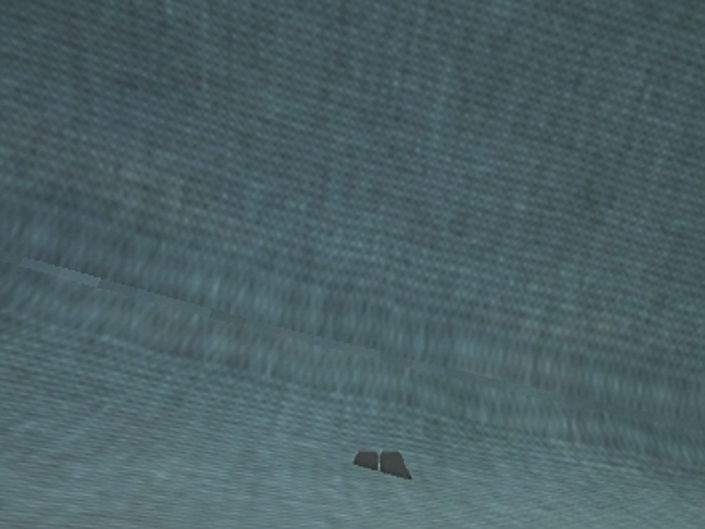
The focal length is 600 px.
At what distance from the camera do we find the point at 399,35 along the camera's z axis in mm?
129

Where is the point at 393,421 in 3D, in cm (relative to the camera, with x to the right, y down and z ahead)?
(0.9, 3.5, 13.3)

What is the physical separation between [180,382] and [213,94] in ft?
0.209

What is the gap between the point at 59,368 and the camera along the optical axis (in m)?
0.118

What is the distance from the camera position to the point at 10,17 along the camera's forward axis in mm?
124

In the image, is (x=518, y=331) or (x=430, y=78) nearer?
(x=430, y=78)

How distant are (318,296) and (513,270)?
1.99 inches

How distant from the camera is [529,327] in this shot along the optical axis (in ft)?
0.510

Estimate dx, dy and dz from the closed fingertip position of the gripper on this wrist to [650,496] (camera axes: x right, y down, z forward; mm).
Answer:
(57, 9, 5)

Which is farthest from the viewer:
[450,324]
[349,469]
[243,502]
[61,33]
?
[450,324]

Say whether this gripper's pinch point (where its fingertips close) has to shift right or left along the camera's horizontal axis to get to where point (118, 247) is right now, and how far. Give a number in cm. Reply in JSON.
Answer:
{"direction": "left", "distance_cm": 6.0}

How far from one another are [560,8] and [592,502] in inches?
3.92

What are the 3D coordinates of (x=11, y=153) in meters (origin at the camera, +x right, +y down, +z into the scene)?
(-0.077, -0.025, 0.137)

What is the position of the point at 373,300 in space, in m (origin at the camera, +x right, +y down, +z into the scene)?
(0.005, 0.009, 0.152)

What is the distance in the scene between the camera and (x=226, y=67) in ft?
0.432

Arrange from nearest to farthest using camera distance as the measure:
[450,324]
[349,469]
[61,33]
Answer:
[349,469] < [61,33] < [450,324]

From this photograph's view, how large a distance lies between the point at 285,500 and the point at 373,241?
0.080m

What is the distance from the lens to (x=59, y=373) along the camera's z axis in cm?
11.6

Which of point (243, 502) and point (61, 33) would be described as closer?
point (243, 502)

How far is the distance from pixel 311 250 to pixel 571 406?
0.252ft

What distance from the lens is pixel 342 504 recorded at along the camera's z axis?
0.278 ft

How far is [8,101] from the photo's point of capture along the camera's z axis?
0.436 feet

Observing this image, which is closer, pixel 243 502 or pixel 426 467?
pixel 243 502

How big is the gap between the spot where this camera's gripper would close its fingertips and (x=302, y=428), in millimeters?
17

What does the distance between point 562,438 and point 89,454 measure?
0.344ft

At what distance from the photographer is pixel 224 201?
145 millimetres

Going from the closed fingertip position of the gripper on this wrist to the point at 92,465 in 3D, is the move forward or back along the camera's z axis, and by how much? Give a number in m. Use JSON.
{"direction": "back", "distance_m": 0.035}
